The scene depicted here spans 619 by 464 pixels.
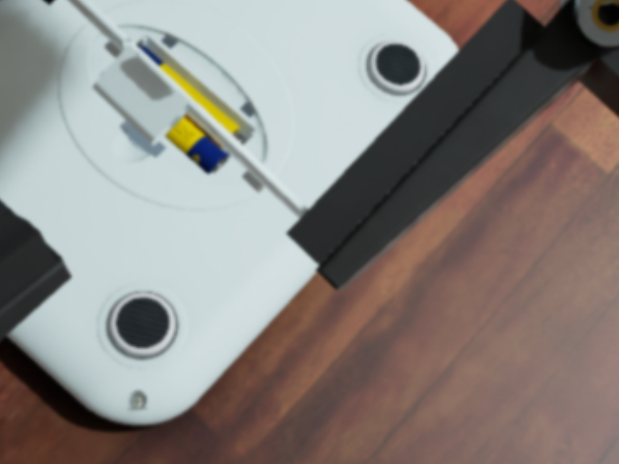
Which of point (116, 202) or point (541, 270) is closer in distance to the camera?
point (116, 202)

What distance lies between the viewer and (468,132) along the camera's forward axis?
203 millimetres

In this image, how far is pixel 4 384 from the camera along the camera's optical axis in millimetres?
388

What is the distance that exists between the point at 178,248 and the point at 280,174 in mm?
41

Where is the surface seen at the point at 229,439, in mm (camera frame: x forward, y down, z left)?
(394, 63, 24)

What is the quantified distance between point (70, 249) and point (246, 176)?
0.563ft

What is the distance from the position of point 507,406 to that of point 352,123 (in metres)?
0.106

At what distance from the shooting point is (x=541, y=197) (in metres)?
0.439

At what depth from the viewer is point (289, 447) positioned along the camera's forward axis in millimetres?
396

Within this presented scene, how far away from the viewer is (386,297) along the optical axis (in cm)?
41.7

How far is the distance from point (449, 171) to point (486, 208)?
235 millimetres

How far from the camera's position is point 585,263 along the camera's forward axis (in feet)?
1.421

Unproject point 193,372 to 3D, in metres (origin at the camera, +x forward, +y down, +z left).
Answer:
(0.386, 0.042, 0.035)

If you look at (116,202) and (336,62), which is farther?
(336,62)

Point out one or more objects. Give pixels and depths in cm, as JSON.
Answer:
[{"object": "yellow battery", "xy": [188, 144], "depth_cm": 40.9}, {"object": "white panel", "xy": [150, 118], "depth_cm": 19.9}]

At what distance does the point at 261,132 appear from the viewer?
0.415 meters

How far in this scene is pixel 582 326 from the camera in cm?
42.5
